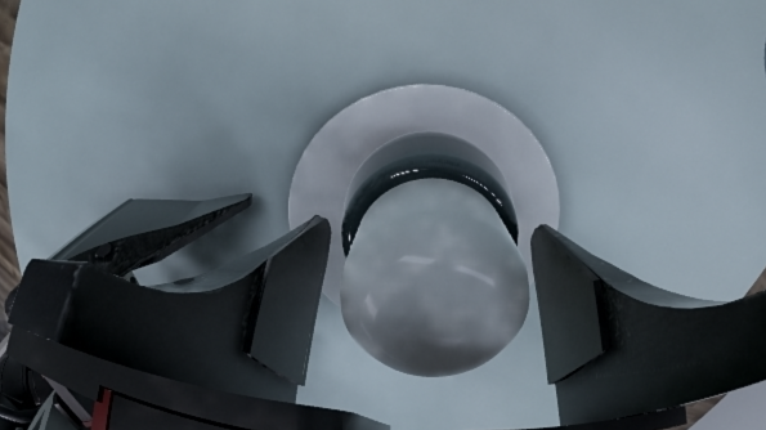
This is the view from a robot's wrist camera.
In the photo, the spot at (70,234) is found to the left of the gripper.
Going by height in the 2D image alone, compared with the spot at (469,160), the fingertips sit lower.
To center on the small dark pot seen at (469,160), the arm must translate right.
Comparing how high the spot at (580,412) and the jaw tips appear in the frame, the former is lower.
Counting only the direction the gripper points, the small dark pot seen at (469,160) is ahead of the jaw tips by 6 mm.
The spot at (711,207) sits 185 mm from the gripper's fingertips.
